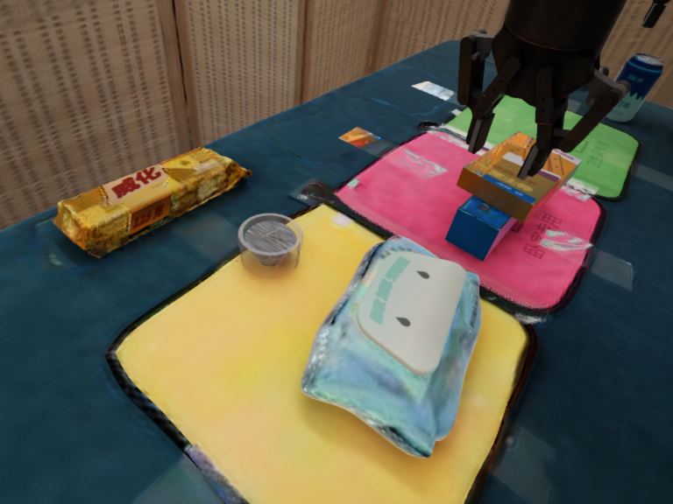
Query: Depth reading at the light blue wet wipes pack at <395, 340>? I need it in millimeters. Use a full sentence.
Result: From where the picture was taken, the light blue wet wipes pack at <395, 340> is about 307 millimetres away.
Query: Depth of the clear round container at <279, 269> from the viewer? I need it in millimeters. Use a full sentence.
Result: From the lens, the clear round container at <279, 269> is about 401 millimetres away.
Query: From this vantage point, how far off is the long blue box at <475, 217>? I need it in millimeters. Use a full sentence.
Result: From the viewpoint of this photo, the long blue box at <475, 217> is 447 millimetres away.
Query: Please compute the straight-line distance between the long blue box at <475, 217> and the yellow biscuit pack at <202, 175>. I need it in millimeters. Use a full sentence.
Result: The actual distance between the long blue box at <475, 217> and the yellow biscuit pack at <202, 175> is close to 303 millimetres.
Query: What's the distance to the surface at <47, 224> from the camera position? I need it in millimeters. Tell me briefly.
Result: The depth of the surface at <47, 224> is 429 millimetres.
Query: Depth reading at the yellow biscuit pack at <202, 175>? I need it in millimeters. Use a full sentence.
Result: Seen from the camera, the yellow biscuit pack at <202, 175> lies at a depth of 459 millimetres.
